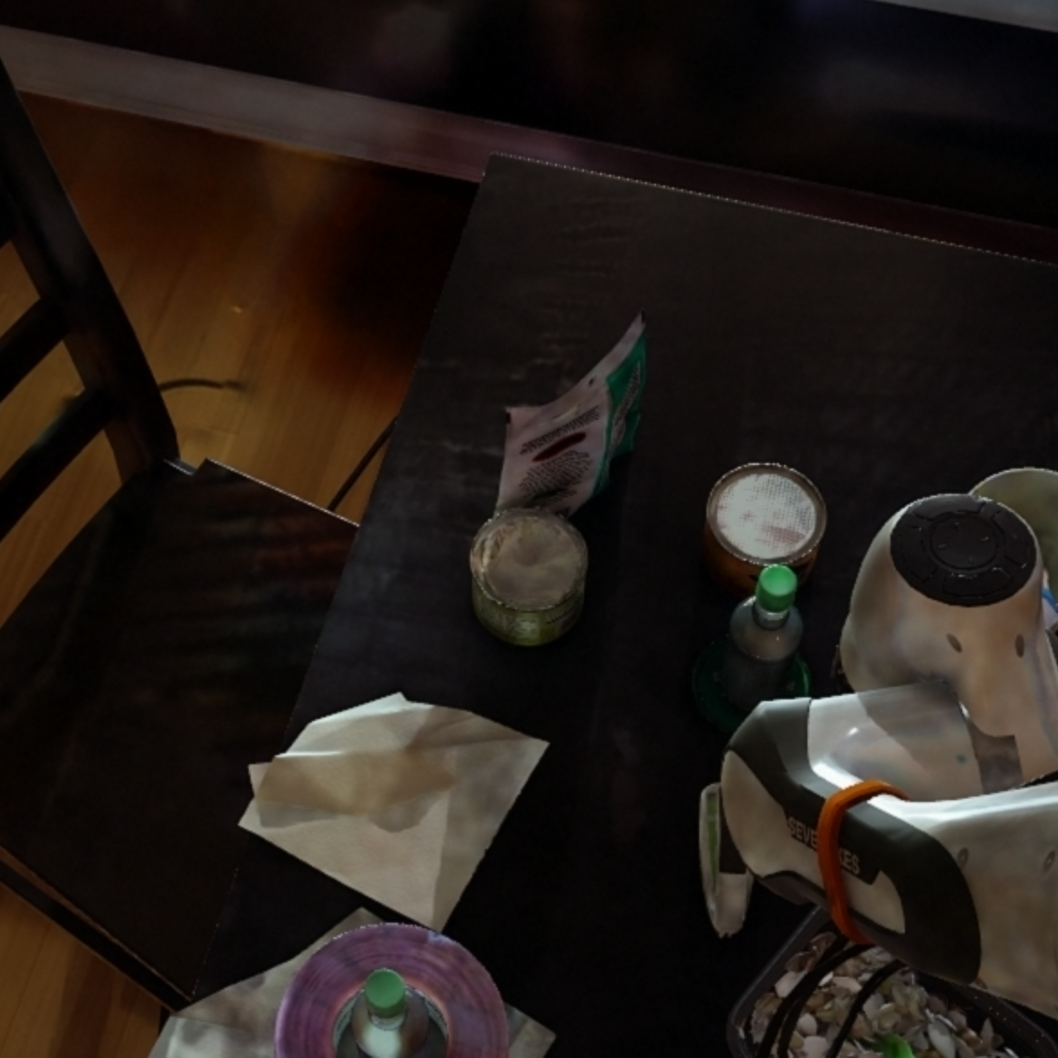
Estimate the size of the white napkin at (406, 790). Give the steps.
Physical size: about 15.8 cm
Opposite edges: (301, 732), (492, 839)
Size in pixels = sqrt((492 - 301)^2 + (839 - 732)^2) = 219 px
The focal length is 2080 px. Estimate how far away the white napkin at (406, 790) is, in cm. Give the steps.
Distance from the camera = focal length * physical size / size in pixels = 2080 * 15.8 / 219 = 150.1 cm
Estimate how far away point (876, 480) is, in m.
1.600
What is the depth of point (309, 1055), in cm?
135.8
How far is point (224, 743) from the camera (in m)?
1.841
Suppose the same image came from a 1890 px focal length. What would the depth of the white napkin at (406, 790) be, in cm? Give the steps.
Distance from the camera = focal length * physical size / size in pixels = 1890 * 15.8 / 219 = 136.4 cm
